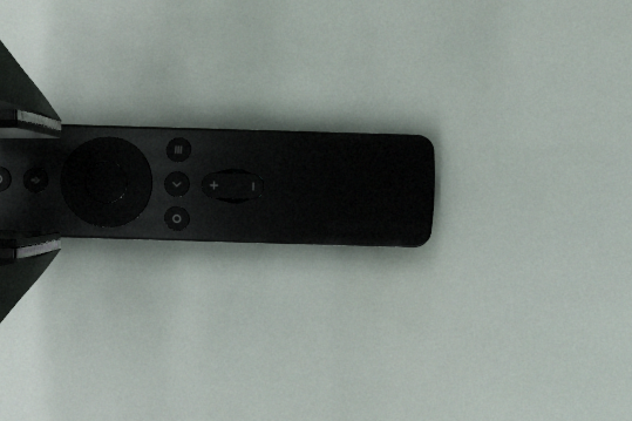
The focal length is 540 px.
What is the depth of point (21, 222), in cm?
17.1
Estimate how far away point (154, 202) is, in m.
0.169
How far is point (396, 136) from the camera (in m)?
0.172
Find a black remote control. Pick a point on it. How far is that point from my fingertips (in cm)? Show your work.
Where the fingertips would meet: at (16, 184), depth ~ 16.0 cm
Black remote control: at (380, 202), depth ~ 16.9 cm
Forward = object depth - fingertip depth = 16.9 - 16.0 = 0.9 cm
Right of the fingertips ~ 11.0 cm
Down from the fingertips ~ 0.5 cm
Distance = sqrt(forward**2 + right**2 + down**2) = sqrt(0.9**2 + 11.0**2 + 0.5**2) = 11.0 cm
